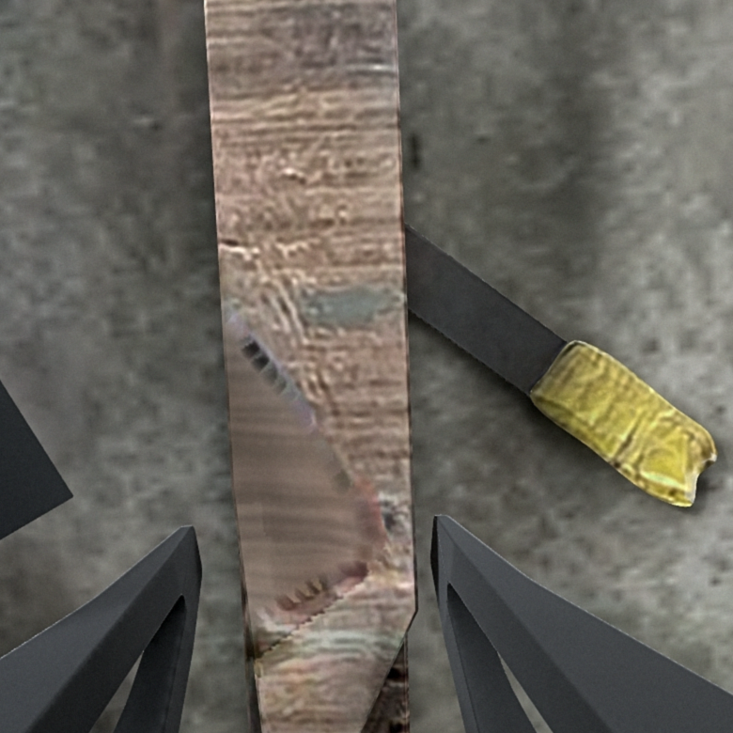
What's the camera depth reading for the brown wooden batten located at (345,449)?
4 inches from the camera.

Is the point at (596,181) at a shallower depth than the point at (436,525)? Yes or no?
no

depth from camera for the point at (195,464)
About 5 inches.

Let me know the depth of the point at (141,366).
Close to 5 inches.

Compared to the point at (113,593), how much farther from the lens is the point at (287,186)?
by 1 inch

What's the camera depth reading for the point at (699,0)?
Roughly 6 inches from the viewpoint.

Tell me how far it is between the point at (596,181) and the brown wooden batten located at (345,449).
4 inches

